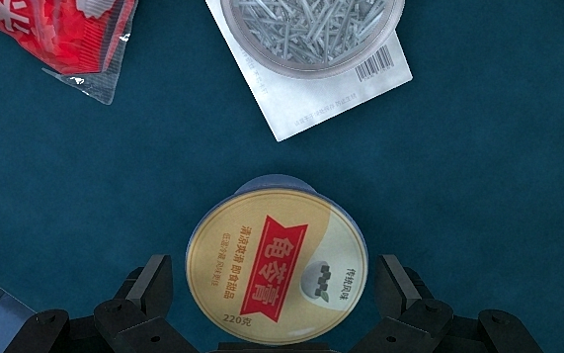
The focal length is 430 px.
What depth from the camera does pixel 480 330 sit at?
0.131m

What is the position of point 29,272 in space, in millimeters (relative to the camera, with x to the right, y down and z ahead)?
(-140, 53, 237)

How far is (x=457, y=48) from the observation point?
20.0 centimetres

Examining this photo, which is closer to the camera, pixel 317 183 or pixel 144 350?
pixel 144 350

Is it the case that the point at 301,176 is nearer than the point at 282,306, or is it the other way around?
the point at 282,306

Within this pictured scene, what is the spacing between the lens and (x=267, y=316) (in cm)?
18.9

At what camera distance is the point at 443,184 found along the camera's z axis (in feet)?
0.732

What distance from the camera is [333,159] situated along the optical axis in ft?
0.713

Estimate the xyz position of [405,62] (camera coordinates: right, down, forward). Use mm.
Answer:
(52, -48, 184)

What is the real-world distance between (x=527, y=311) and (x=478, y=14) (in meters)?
0.169

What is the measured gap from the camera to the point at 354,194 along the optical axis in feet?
0.735

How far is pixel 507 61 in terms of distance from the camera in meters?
0.202

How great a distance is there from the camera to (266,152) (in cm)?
21.5

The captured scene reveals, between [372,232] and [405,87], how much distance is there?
7.7cm

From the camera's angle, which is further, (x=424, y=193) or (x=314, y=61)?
(x=424, y=193)

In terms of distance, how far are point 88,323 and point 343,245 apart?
0.098 m

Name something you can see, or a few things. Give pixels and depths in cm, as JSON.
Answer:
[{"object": "round tapered container", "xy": [282, 273], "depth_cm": 18.2}]

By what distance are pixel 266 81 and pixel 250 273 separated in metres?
0.081
